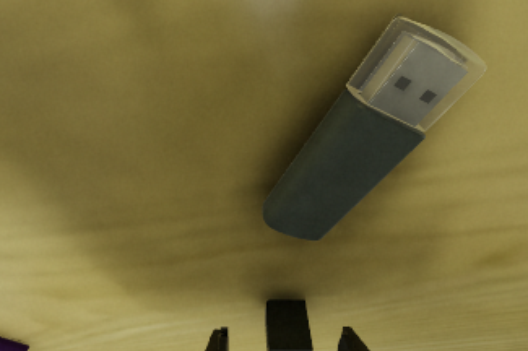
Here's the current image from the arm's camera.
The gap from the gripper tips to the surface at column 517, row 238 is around 86 millimeters.
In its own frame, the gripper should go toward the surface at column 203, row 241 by 27 millimeters to the left and 41 millimeters up.
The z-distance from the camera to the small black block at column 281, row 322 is 101 millimeters.
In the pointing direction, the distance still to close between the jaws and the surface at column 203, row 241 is 6 millimeters.
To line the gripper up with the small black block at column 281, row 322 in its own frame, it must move 1 millimeter up.
